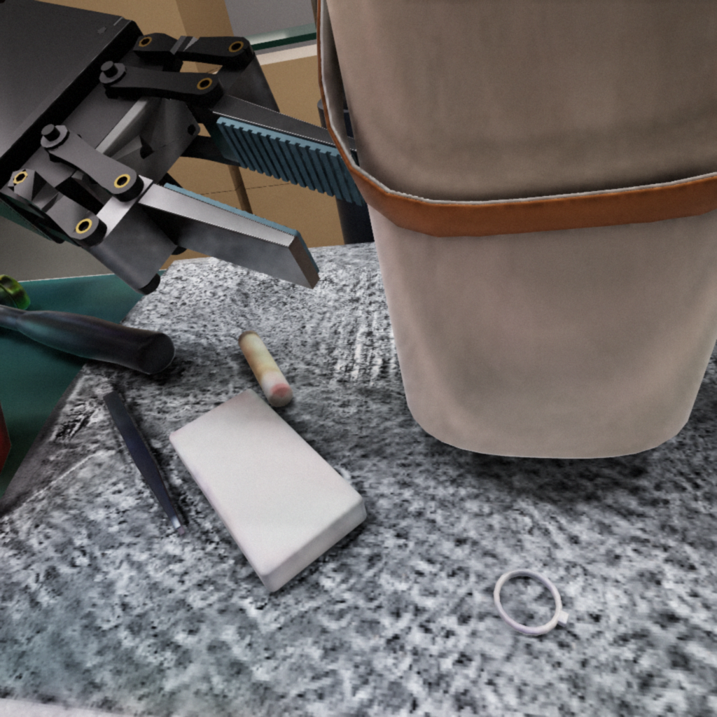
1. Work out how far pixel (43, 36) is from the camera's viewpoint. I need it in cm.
The distance from the camera to pixel (43, 36) is 21.7 cm.
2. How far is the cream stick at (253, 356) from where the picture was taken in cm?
The distance from the camera to the cream stick at (253, 356) comes out to 26.1 cm.
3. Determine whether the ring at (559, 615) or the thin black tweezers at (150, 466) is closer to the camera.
Of the ring at (559, 615) and the thin black tweezers at (150, 466), the one in front from the camera's view is the ring.
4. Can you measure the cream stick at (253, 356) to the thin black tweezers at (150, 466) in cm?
The distance separating the cream stick at (253, 356) and the thin black tweezers at (150, 466) is roughly 7.5 cm.
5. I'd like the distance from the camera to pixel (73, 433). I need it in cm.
From the viewpoint of this photo, pixel (73, 433) is 25.6 cm away.
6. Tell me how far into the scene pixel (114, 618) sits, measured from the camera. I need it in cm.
The distance from the camera to pixel (114, 618) is 17.1 cm.
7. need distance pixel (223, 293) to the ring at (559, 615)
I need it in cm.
Between pixel (223, 293) and the ring at (559, 615), the distance is 28.7 cm.
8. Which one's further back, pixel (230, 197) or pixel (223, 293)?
Out of pixel (230, 197) and pixel (223, 293), the one further from the camera is pixel (230, 197).
